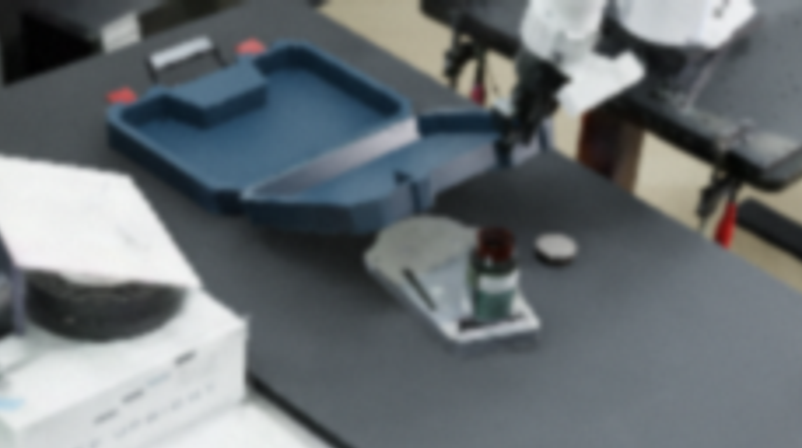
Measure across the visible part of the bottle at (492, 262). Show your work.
Physical span ≈ 12.2 cm
Endpoints: (485, 325), (496, 228)
Apparent span = √((496 - 485)² + (325 - 228)²) = 98 px
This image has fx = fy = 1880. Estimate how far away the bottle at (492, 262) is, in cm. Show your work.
Depth = focal length · physical span / apparent span = 1880 · 12.2 / 98 = 234.0 cm
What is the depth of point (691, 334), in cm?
245.0
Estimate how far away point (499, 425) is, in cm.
226.8
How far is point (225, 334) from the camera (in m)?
2.208
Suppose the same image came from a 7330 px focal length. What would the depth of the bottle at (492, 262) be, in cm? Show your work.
Depth = focal length · physical span / apparent span = 7330 · 12.2 / 98 = 912.5 cm
